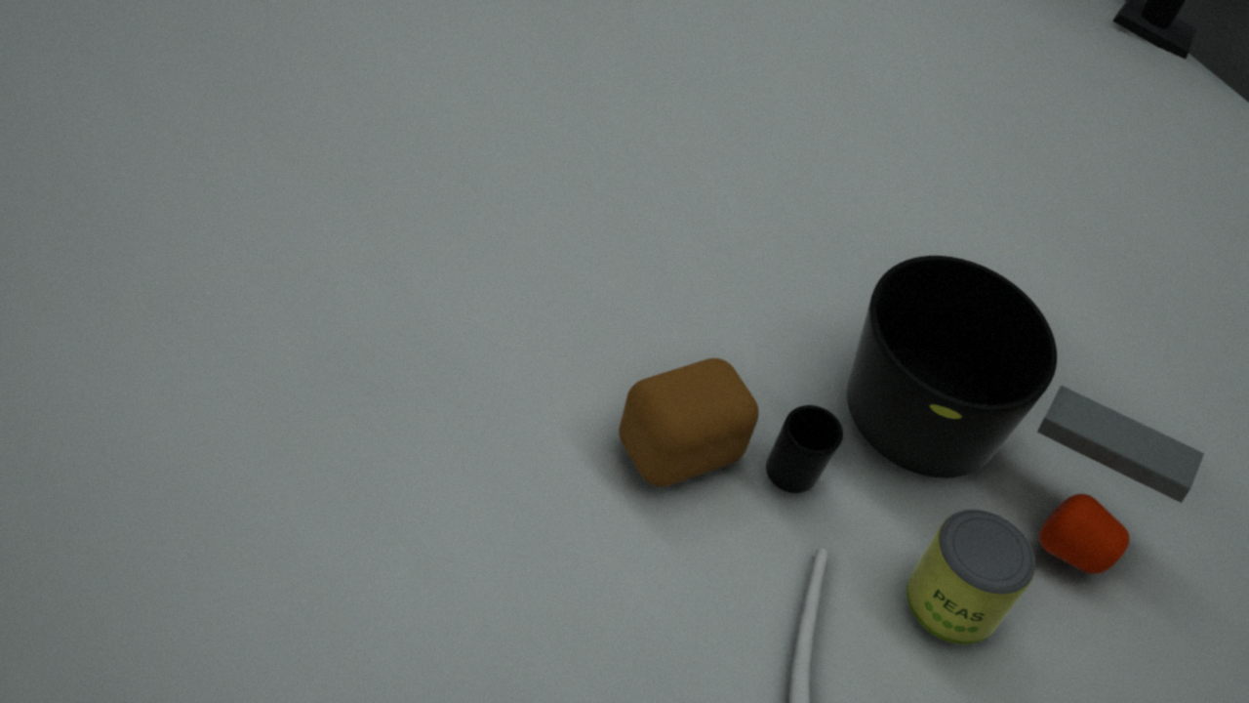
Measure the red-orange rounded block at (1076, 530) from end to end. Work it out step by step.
Actual size ≈ 3.8 cm
Edges: (1054, 510), (1114, 564)
Size in the image = √((1114 − 1054)² + (564 − 510)²) = 81 px
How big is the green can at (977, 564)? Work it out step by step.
Actual size ≈ 6.5 cm
Edges: (932, 634), (1007, 520)
Size in the image = √((1007 − 932)² + (634 − 520)²) = 136 px
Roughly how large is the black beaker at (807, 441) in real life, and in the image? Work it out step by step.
Actual size ≈ 4.7 cm
Edges: (783, 490), (824, 409)
Size in the image = √((824 − 783)² + (490 − 409)²) = 91 px
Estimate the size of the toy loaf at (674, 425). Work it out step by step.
Actual size ≈ 6.9 cm
Edges: (622, 444), (754, 397)
Size in the image = √((754 − 622)² + (444 − 397)²) = 140 px
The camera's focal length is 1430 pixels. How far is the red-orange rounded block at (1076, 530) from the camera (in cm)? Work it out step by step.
Distance = focal length × actual size ÷ size in the image = 1430 × 3.8 ÷ 81 = 67.1 cm
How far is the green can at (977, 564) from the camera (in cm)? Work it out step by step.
Distance = focal length × actual size ÷ size in the image = 1430 × 6.5 ÷ 136 = 68.3 cm
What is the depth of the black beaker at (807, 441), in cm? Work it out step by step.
Distance = focal length × actual size ÷ size in the image = 1430 × 4.7 ÷ 91 = 73.9 cm
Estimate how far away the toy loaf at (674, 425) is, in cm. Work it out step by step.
Distance = focal length × actual size ÷ size in the image = 1430 × 6.9 ÷ 140 = 70.5 cm
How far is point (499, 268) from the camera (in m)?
0.783
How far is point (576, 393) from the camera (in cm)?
73.7
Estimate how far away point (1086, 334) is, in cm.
82.1
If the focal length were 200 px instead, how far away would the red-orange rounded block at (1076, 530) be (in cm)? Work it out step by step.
Distance = focal length × actual size ÷ size in the image = 200 × 3.8 ÷ 81 = 9.4 cm
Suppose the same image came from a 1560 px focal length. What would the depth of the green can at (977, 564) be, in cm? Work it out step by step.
Distance = focal length × actual size ÷ size in the image = 1560 × 6.5 ÷ 136 = 74.6 cm
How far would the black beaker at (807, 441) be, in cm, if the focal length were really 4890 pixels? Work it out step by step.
Distance = focal length × actual size ÷ size in the image = 4890 × 4.7 ÷ 91 = 252.6 cm
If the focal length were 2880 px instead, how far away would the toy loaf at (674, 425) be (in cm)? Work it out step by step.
Distance = focal length × actual size ÷ size in the image = 2880 × 6.9 ÷ 140 = 141.9 cm
